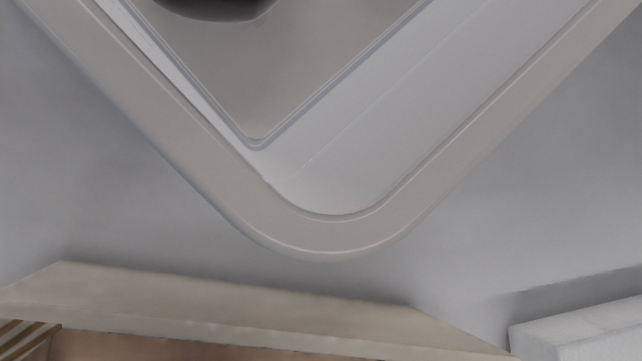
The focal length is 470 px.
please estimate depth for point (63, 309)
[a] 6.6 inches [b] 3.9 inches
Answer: [b] 3.9 inches
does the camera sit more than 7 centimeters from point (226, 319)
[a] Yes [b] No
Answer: [a] Yes
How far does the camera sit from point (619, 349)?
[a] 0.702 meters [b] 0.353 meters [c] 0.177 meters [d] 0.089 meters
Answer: [c] 0.177 meters
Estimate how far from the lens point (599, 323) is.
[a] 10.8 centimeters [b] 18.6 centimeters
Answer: [b] 18.6 centimeters
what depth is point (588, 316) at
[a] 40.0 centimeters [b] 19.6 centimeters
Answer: [b] 19.6 centimeters
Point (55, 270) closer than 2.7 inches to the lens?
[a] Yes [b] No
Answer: [b] No
